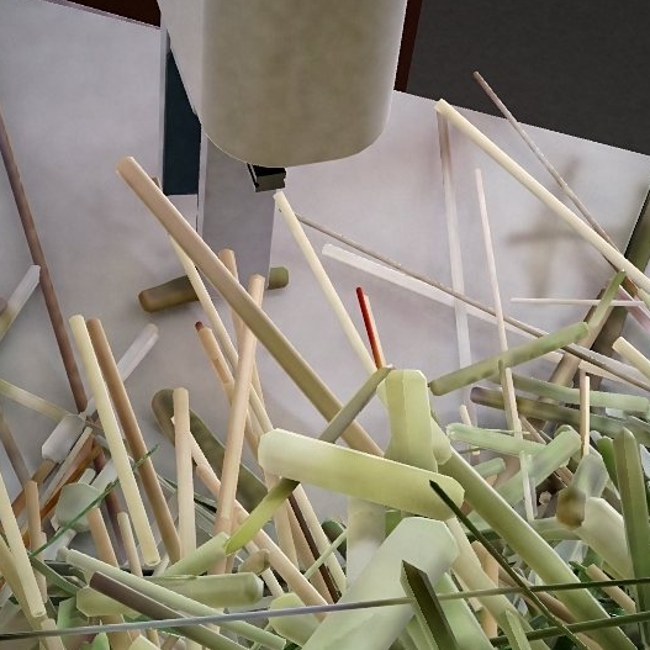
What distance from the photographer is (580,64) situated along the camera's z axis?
1.494 m

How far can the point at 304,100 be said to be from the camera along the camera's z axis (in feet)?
1.926

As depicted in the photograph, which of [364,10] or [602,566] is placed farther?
[364,10]

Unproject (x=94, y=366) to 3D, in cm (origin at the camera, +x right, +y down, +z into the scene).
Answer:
(-4.1, 0.7, 46.7)

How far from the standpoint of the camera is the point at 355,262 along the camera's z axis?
0.759 m

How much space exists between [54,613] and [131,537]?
2.8 centimetres

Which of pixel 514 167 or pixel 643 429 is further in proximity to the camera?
pixel 643 429

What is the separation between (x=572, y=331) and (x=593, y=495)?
0.056 m

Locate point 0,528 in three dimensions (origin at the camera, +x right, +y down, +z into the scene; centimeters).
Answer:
(-8.4, 5.3, 68.8)

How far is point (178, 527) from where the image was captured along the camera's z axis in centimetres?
68.9

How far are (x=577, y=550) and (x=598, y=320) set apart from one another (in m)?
0.315

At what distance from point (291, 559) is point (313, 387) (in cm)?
21.5

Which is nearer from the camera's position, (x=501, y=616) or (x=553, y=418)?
(x=501, y=616)

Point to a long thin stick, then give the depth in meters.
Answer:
(22, 473), 0.701 meters

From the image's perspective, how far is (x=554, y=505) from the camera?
69.8 cm

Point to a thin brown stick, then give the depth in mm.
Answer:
(21, 201), 767 mm

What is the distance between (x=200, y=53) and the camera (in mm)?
594

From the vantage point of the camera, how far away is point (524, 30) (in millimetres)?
1510

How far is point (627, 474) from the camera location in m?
0.341

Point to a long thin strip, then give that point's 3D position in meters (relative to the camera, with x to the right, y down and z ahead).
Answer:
(455,249), at (0.037, -0.022, 0.759)
